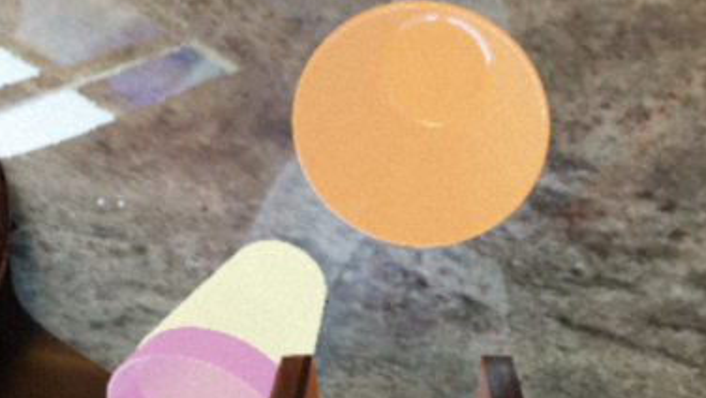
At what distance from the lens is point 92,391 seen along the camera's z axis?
1.189ft

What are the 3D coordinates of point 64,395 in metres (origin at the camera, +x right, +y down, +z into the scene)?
(-0.198, 0.137, 0.356)

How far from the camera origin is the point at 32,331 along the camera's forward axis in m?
0.36

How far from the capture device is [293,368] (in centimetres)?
10.8

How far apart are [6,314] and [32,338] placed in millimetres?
24

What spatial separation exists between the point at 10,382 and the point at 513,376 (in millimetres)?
377

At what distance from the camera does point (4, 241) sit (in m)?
0.30

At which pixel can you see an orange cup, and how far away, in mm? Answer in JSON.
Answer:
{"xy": [385, 81], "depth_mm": 224}

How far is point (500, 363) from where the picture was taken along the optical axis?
105 mm

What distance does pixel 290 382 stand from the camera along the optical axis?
10.5 centimetres

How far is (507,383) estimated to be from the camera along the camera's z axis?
100mm

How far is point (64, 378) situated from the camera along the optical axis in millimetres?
361

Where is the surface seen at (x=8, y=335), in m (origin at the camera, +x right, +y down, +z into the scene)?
(-0.238, 0.095, 0.361)

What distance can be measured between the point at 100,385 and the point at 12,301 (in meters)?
0.08
